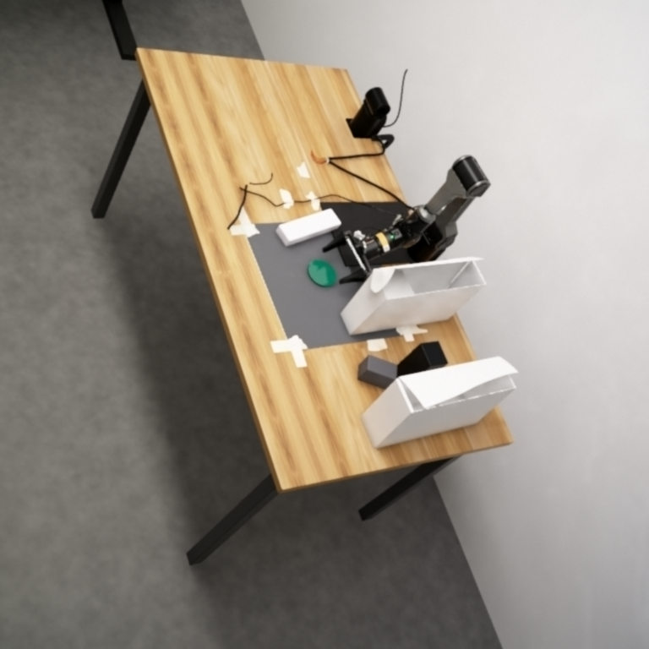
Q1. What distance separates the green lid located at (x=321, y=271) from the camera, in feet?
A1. approx. 7.8 ft

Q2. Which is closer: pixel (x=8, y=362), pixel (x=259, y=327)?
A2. pixel (x=259, y=327)

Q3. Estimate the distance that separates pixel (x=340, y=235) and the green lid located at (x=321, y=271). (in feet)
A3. approx. 0.4 ft

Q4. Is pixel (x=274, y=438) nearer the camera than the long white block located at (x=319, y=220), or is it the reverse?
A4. pixel (x=274, y=438)

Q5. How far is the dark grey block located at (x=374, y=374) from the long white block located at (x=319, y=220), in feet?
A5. approx. 1.6 ft

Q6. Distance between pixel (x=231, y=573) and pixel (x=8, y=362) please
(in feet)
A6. approx. 3.1 ft

